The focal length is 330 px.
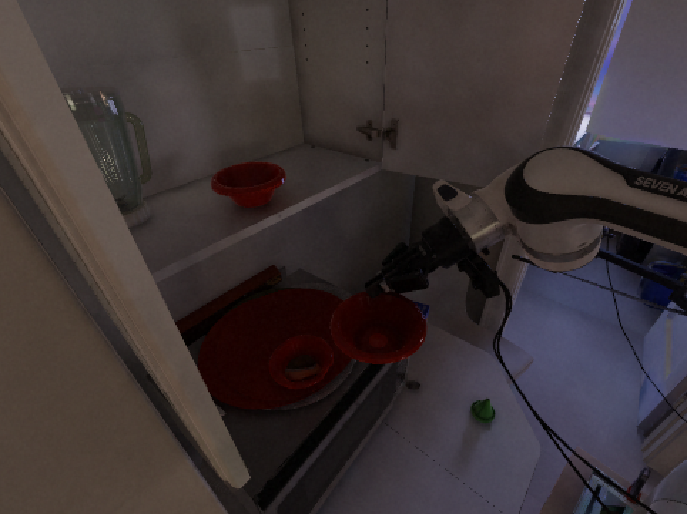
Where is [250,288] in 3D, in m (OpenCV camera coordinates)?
(-0.298, 0.098, 1.043)

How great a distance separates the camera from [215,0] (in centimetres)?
70.2

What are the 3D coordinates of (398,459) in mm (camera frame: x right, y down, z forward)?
(153, 567, 921)

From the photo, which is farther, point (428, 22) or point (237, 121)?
point (237, 121)

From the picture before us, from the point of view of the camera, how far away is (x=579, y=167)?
1.147 feet

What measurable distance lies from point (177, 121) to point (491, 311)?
1.59 meters

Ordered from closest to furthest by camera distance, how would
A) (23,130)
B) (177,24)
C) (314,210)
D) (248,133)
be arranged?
(23,130) → (177,24) → (248,133) → (314,210)

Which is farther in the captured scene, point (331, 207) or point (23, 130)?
point (331, 207)

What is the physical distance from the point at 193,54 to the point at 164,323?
29.50 inches

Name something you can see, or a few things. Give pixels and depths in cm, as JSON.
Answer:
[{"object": "cabinet door", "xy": [9, 74], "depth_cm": 10.0}, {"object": "red place mat", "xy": [218, 383], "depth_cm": 77.9}, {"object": "red bowl", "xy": [362, 332], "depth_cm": 56.0}]

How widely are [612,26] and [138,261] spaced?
1375 millimetres

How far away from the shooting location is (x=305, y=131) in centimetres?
99.5

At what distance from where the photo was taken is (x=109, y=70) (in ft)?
2.00

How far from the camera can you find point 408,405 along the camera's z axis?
105.0 cm

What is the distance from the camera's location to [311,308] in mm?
970

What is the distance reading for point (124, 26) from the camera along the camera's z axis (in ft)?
1.99

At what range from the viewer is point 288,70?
35.01 inches

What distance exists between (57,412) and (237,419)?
0.58 meters
